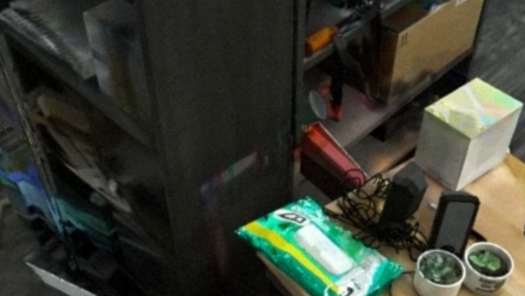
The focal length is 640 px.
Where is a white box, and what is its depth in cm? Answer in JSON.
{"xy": [470, 149], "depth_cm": 125.1}
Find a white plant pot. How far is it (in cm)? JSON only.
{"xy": [434, 269], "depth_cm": 113.9}
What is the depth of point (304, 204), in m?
1.307
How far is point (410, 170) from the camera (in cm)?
116.1
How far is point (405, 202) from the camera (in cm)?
116.9
